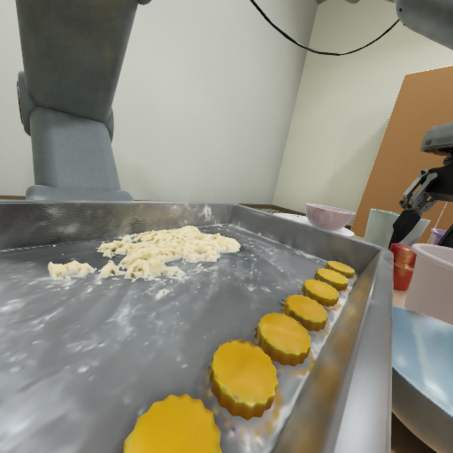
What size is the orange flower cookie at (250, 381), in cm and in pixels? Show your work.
Real size ≈ 3.5 cm
Edges: (209, 369), (276, 389)
Apparent size = √((276 - 209)² + (389 - 369)²) = 70 px
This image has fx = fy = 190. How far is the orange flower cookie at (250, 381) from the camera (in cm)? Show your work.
Distance from the camera = focal length · real size / apparent size = 190 · 3.5 / 70 = 9.5 cm
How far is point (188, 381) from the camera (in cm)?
10.0
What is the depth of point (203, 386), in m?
0.100
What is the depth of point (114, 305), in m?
0.143
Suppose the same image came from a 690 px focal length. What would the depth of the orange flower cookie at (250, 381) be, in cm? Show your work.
Distance from the camera = focal length · real size / apparent size = 690 · 3.5 / 70 = 34.5 cm
